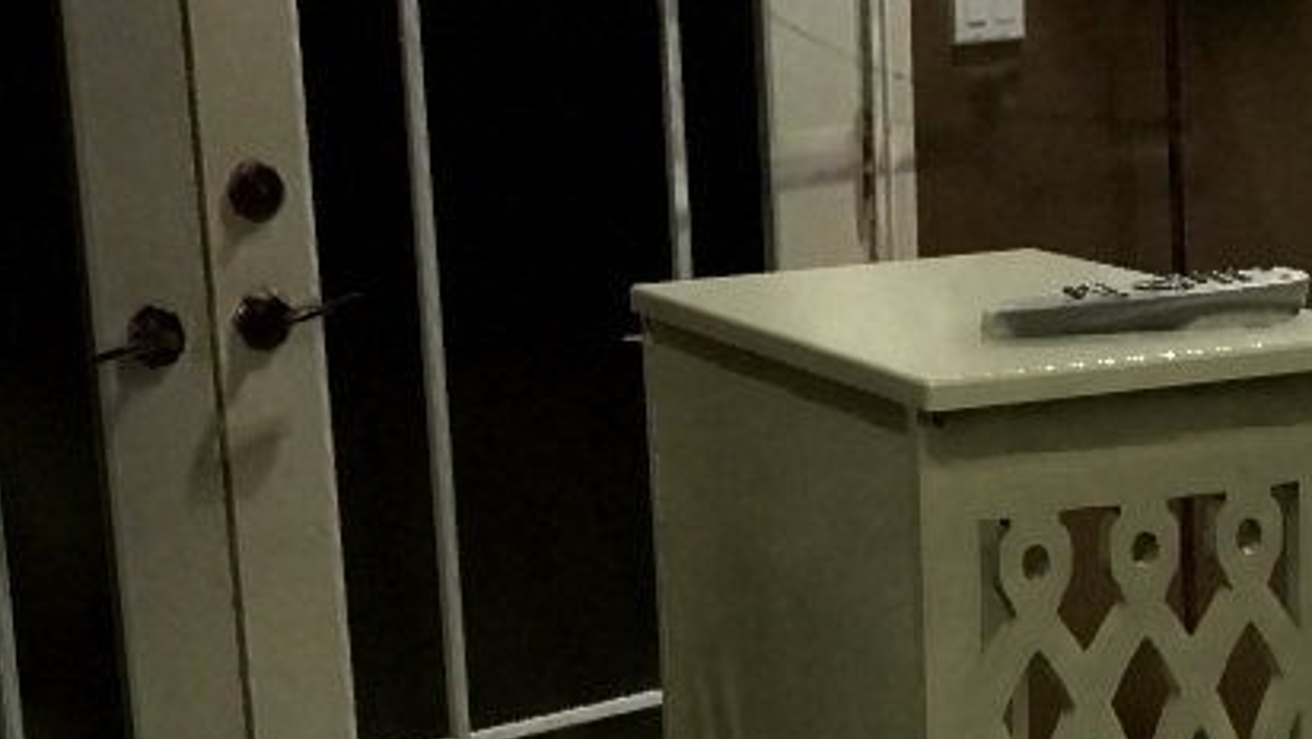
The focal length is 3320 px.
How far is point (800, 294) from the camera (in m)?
1.827
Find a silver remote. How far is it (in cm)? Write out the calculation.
Location: (1227, 291)
Edge pixels: (981, 315), (1305, 294)
Apparent size = sqrt((1305 - 981)^2 + (315 - 294)^2) = 325 px
Real size: about 16.0 cm
Depth = focal length * real size / apparent size = 3320 * 16.0 / 325 = 163.4 cm
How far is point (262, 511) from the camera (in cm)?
362.9
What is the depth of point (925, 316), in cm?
172.3
